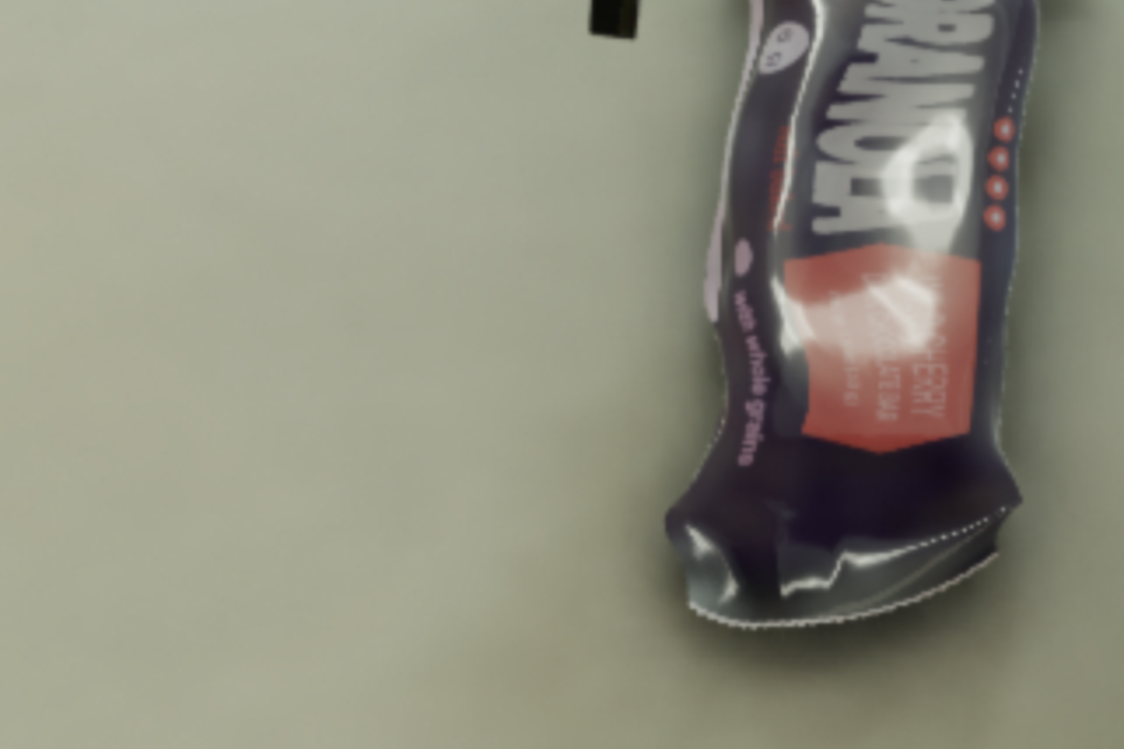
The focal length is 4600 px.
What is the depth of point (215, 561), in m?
0.680
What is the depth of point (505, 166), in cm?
72.1
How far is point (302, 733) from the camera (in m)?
0.663
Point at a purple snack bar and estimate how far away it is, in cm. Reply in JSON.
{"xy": [919, 477], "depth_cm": 66.7}
